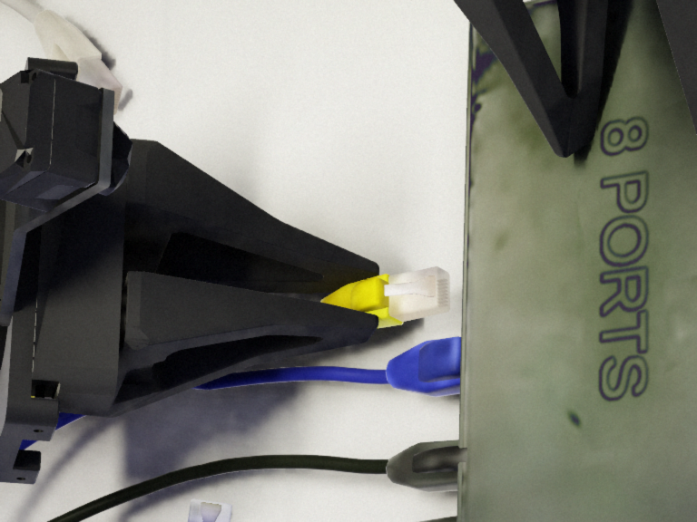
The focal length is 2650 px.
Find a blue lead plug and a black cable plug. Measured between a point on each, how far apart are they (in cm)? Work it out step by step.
Blue lead plug: pixel (416, 366), depth ≈ 71.4 cm
Black cable plug: pixel (439, 466), depth ≈ 69.4 cm
Difference in the image plane ≈ 2.6 cm
Depth difference = 71.4 − 69.4 = 2.0 cm
Straight-line distance = √(difference in the image plane² + depth difference²) = √(2.6² + 2.0²) = 3.3 cm
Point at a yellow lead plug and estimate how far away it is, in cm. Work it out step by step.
Location: (389, 301)
Edges: (382, 274), (391, 326)
Span in the image = √((391 − 382)² + (326 − 274)²) = 53 px
Physical span ≈ 1.5 cm
Distance from the camera = focal length × physical span / span in the image = 2650 × 1.5 / 53 = 75.0 cm
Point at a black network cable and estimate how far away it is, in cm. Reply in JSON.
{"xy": [301, 464], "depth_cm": 72.7}
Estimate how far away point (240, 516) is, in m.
0.76
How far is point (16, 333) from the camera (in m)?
0.67
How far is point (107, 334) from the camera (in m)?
0.68
